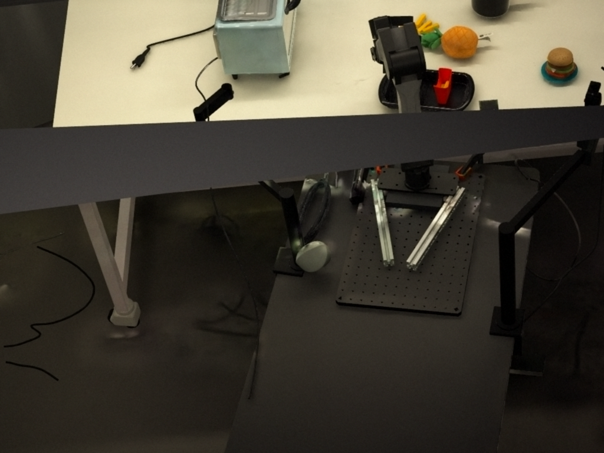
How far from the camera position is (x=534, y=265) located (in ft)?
14.48

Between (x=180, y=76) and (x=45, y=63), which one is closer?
(x=180, y=76)

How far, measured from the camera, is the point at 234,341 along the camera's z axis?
436.0cm

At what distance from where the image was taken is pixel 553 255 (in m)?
4.43

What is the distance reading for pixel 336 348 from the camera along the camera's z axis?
10.923 feet

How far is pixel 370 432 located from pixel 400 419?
0.08 m

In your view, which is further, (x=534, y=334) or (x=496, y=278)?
(x=534, y=334)

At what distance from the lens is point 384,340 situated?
332.8cm

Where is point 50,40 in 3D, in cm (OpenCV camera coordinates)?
(-85.7, -63.2, 482.9)

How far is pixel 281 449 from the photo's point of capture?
10.394 feet

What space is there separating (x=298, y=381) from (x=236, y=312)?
1.17 metres

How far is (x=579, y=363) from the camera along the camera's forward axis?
4159 millimetres

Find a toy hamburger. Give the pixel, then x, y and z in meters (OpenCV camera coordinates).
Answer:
[557,57], at (0.680, -0.450, 3.778)

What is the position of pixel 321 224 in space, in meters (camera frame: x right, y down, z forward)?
(0.050, -0.005, 3.566)

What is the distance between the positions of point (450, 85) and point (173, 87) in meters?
0.78

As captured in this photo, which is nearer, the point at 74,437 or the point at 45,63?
the point at 74,437

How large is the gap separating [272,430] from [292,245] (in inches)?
18.77

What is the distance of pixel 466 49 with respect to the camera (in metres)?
3.87

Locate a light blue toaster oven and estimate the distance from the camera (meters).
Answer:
[233,48], 3.868 meters
